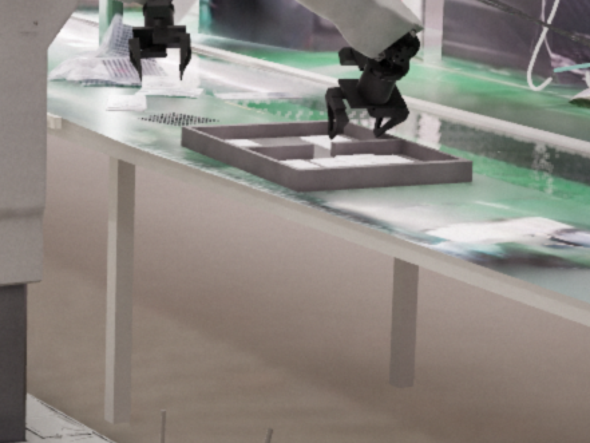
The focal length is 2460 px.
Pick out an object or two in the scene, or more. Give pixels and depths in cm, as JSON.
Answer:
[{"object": "dotted square sheet", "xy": [182, 119], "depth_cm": 442.0}]

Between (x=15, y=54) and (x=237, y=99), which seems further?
(x=237, y=99)

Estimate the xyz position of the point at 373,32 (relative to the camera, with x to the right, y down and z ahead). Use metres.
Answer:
(0.123, -0.295, 3.845)

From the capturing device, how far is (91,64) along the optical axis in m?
4.892

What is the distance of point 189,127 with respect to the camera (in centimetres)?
413.1

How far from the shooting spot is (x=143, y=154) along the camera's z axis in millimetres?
4163

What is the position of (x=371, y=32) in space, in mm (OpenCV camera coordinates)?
(119, -295, 3842)

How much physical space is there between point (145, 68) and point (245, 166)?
1.016 m

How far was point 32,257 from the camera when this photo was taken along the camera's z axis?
4052 millimetres

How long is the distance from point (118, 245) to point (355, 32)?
1.350m

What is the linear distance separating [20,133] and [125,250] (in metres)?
1.097

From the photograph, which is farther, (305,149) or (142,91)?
(142,91)

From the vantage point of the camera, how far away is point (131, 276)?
5081mm

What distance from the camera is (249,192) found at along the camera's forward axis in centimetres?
385.8

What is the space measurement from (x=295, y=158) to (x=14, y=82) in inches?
18.50

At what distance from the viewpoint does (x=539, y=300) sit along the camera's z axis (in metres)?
3.213

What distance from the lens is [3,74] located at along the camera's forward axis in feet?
12.974

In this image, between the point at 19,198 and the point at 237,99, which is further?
the point at 237,99
